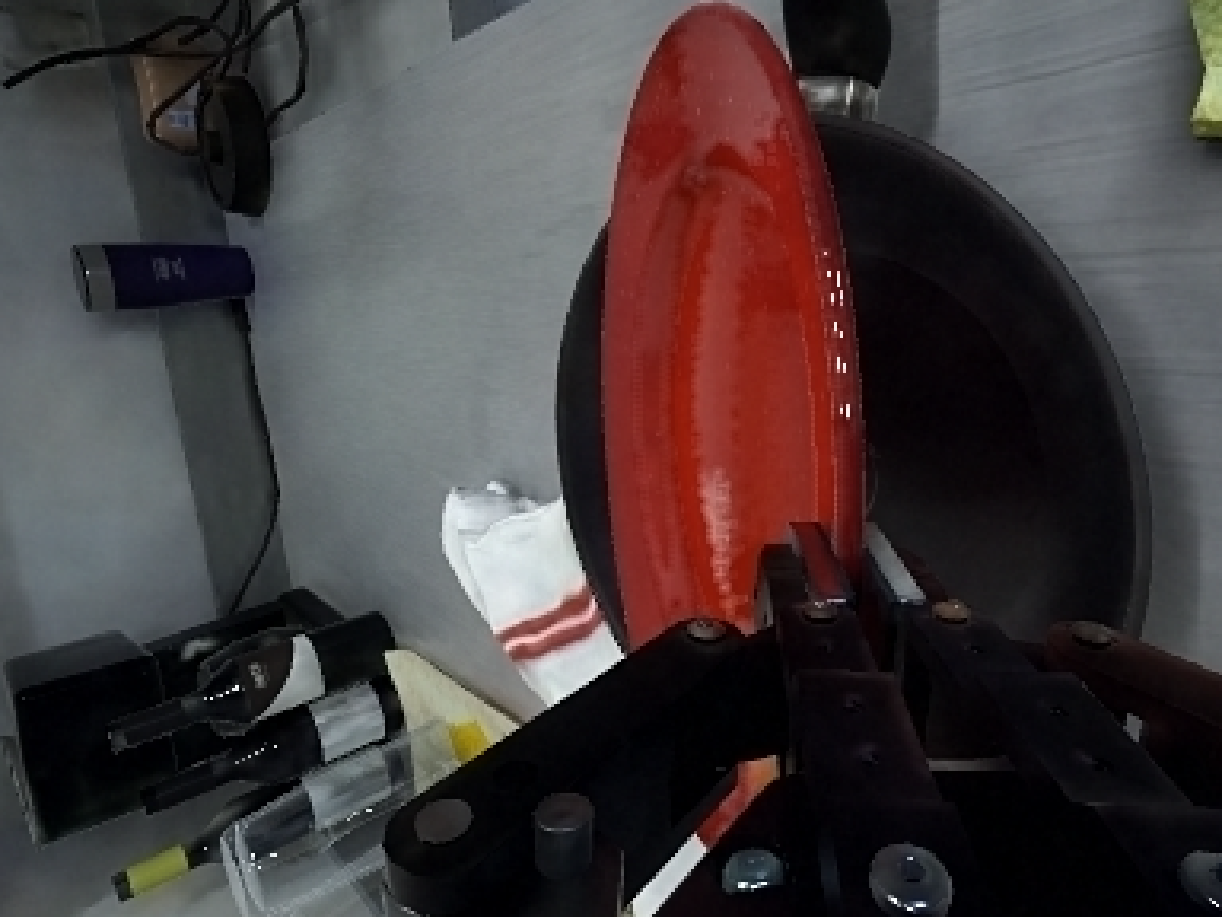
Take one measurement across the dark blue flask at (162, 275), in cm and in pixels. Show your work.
Physical span ≈ 7.7 cm
Endpoints: (162, 242), (162, 308)
Apparent span = 308 - 242 = 66 px
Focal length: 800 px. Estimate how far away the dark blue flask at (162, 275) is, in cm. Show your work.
Depth = focal length · physical span / apparent span = 800 · 7.7 / 66 = 93.3 cm
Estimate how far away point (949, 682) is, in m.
0.108
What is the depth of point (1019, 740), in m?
0.089
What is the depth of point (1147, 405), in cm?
28.6
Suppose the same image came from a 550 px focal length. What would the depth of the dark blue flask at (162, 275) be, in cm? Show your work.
Depth = focal length · physical span / apparent span = 550 · 7.7 / 66 = 64.2 cm
